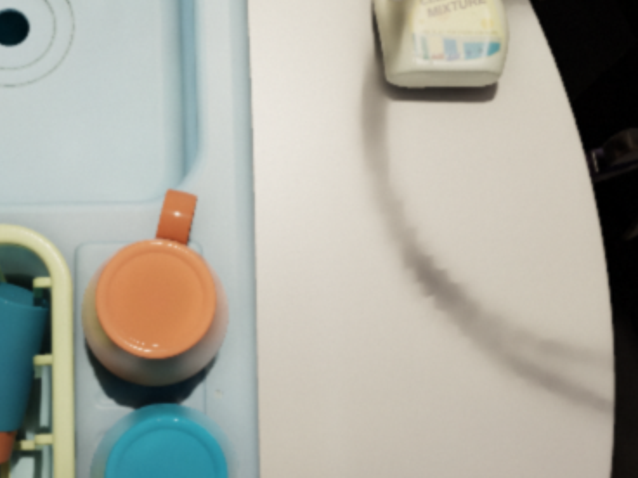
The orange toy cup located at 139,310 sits 49.6cm from the camera.
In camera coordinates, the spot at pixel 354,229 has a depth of 65.9cm.
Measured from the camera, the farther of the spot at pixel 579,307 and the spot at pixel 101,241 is the spot at pixel 579,307.
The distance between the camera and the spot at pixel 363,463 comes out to 63.8cm.
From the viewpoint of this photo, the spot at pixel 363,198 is 66.3cm away.
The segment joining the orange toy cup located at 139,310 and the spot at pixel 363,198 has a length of 19.5cm.
